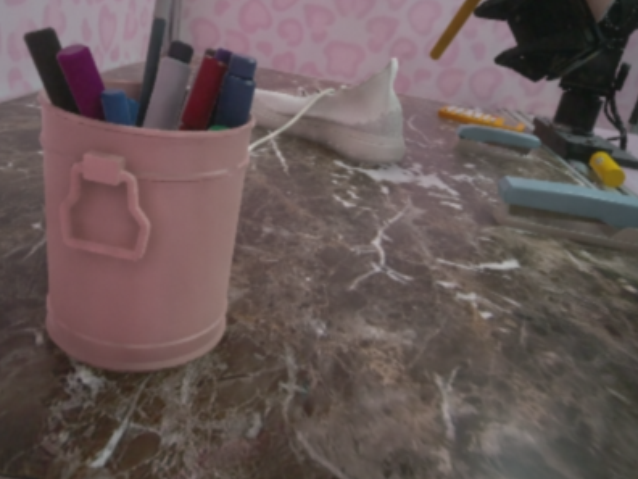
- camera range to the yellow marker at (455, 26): 0.513 meters
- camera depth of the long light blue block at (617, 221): 0.528 meters
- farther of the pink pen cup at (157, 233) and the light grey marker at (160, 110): the light grey marker
